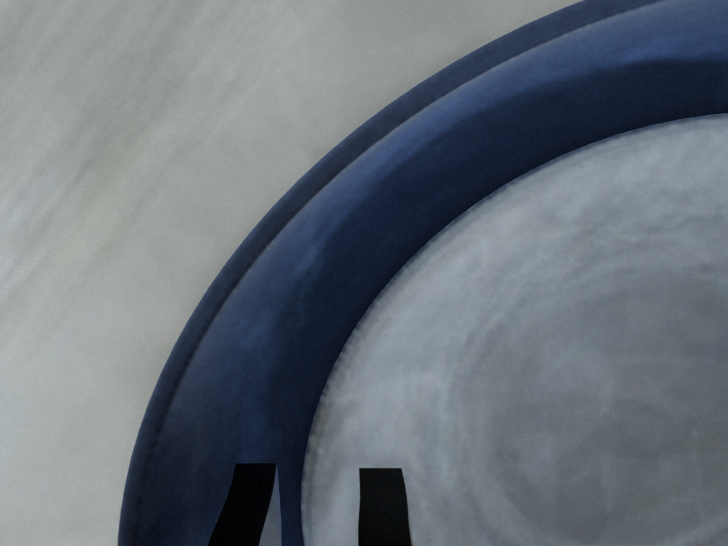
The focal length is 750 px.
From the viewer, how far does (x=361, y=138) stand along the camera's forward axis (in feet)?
0.261

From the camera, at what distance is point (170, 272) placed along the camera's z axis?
0.517 ft

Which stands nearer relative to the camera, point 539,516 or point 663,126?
point 663,126

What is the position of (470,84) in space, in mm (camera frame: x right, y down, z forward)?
(13, -23, 92)

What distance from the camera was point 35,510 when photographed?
171 mm

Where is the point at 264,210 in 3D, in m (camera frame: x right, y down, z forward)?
(-0.021, -0.013, 0.155)

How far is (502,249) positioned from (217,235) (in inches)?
2.38

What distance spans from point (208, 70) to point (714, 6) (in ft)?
0.302

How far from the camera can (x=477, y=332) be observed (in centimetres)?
14.8

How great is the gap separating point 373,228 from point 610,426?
68 mm

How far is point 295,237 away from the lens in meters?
0.109

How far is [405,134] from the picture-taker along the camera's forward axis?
0.347 ft

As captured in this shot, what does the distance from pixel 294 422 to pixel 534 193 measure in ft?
0.223

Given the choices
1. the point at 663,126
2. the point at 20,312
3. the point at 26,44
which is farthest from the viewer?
the point at 20,312

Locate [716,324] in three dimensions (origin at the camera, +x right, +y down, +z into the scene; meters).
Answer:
(0.071, 0.010, 0.150)

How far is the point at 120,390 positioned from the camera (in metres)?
0.164

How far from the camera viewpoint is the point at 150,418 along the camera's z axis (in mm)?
90

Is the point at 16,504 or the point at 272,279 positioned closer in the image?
the point at 272,279

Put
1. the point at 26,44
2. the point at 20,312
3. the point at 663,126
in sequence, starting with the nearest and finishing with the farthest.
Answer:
the point at 663,126
the point at 26,44
the point at 20,312

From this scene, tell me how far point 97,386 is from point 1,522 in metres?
0.041

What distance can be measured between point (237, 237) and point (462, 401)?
0.058 metres

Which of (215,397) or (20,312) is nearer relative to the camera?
(215,397)

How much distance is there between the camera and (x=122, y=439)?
0.549 ft
